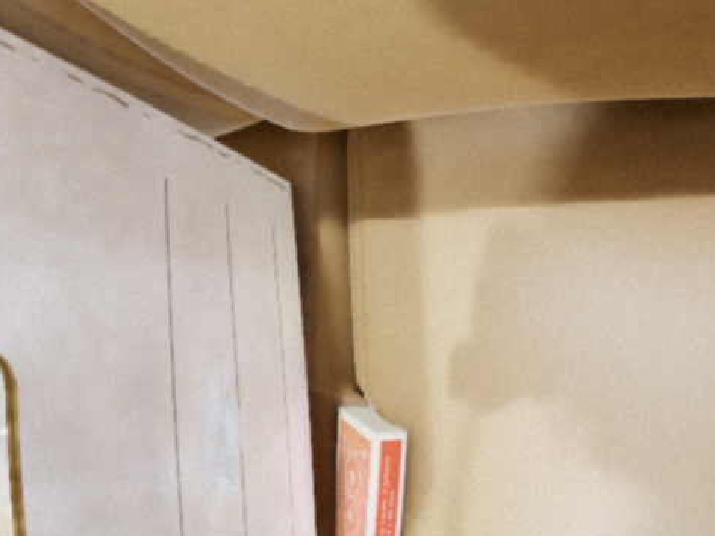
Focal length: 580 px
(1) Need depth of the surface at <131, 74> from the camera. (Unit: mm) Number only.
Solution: 219
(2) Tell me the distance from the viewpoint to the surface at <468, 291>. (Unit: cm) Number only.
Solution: 28
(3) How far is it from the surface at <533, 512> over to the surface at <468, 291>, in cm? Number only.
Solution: 11
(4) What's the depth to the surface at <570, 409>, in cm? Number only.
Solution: 23
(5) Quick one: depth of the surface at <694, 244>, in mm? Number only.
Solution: 221
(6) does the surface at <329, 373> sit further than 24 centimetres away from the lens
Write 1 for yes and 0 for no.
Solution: 1
